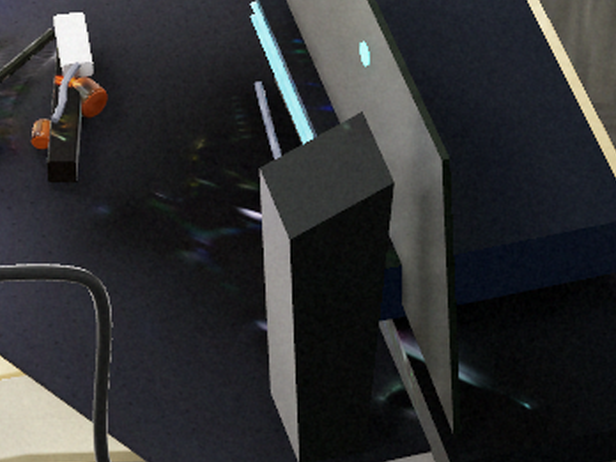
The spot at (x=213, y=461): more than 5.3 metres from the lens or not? no
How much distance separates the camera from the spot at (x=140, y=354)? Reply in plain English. Depth: 4.22 metres.
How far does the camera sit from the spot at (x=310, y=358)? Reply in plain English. About 4.01 metres.
